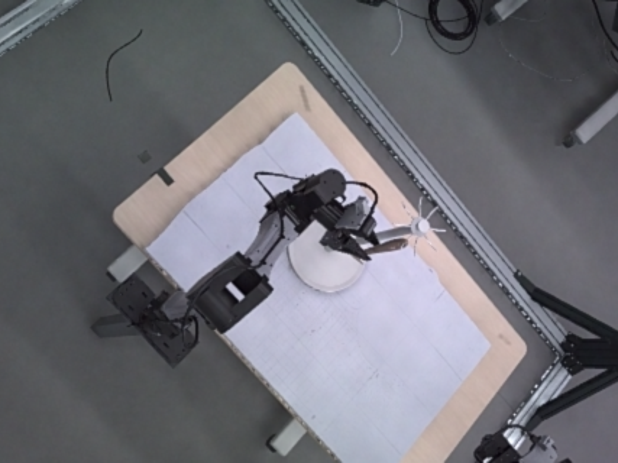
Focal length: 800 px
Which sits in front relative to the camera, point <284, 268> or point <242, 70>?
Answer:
Point <284, 268>
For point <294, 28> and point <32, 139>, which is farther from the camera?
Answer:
Point <294, 28>
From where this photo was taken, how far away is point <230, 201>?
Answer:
6.0 ft
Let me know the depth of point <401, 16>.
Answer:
9.4 ft
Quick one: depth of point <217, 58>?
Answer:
8.4 ft
